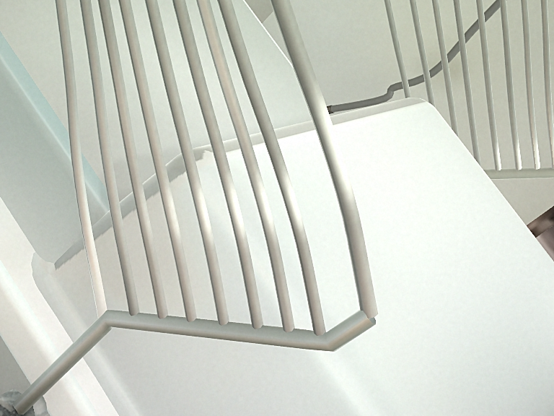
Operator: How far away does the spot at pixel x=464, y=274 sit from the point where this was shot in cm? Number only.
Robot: 53.0
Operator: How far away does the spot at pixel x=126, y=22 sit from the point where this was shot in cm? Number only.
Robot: 36.3
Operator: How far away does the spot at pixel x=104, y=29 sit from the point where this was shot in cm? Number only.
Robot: 37.6
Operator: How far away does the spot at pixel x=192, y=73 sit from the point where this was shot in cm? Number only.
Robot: 34.3
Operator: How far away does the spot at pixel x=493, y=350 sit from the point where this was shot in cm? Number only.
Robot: 49.9
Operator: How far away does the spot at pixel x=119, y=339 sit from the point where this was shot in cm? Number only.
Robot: 47.3
